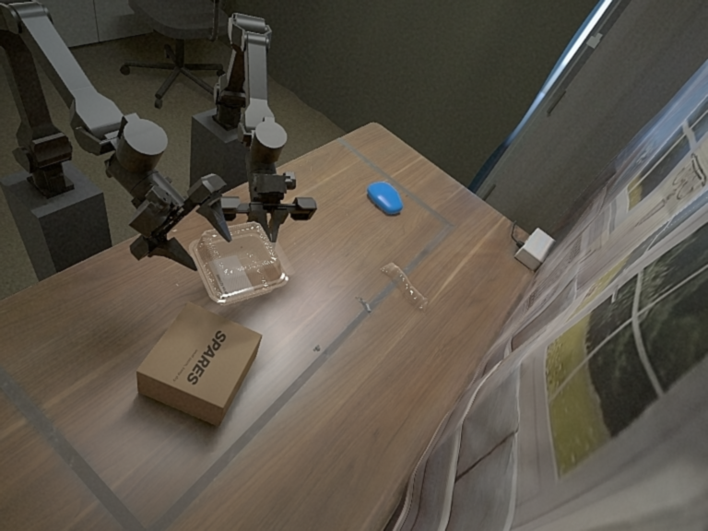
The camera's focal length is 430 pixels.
Query: does point x=513, y=476 sit further than 34 cm away from the lens
Return a boolean.
Result: true
Query: does the white power outlet box at x=528, y=257 sit further than 52 cm away from the lens
Return a boolean.
Result: true
Query: does point x=174, y=140 sit further than 370 cm away from the lens
Return a boolean.
Result: false
Query: does the clear plastic packet at x=392, y=270 sit further than 80 cm away from the lens
Return a boolean.
Result: true
Query: does point x=307, y=489 sit further than 40 cm away from the lens
Return a boolean.
Result: true
Query: does the brown cardboard packing box at x=205, y=359 sit further than 29 cm away from the lens
Return a boolean.
Result: true
Query: Give me the difference in range between the blue case at x=393, y=200 and the clear clamshell container at x=249, y=277, the first being farther. I need it in cm.
Result: 53.0 cm
